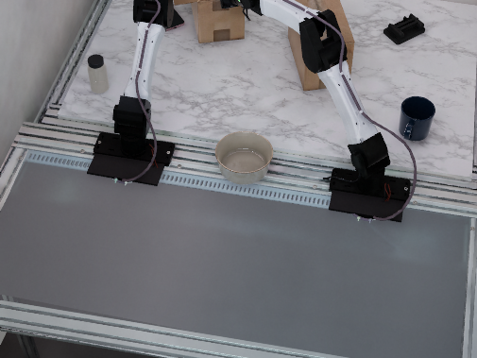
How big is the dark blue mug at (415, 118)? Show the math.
Actual size ≈ 12.1 cm
Edge pixels: (413, 141), (419, 96)
Size in the image = √((419 − 413)² + (141 − 96)²) = 45 px
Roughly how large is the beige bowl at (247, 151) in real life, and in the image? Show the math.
Actual size ≈ 13.8 cm
Edge pixels: (216, 158), (271, 158)
Size in the image = 271 − 216 = 55 px
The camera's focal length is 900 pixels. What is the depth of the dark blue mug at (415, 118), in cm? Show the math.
Distance from the camera = focal length × actual size ÷ size in the image = 900 × 12.1 ÷ 45 = 242.0 cm
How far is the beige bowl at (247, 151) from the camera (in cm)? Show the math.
Distance from the camera = focal length × actual size ÷ size in the image = 900 × 13.8 ÷ 55 = 225.8 cm
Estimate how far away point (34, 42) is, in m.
2.36
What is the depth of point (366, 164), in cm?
216.8
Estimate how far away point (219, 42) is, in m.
2.61
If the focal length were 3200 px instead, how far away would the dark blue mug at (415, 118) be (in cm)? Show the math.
Distance from the camera = focal length × actual size ÷ size in the image = 3200 × 12.1 ÷ 45 = 860.4 cm
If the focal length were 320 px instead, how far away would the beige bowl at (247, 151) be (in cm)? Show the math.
Distance from the camera = focal length × actual size ÷ size in the image = 320 × 13.8 ÷ 55 = 80.3 cm
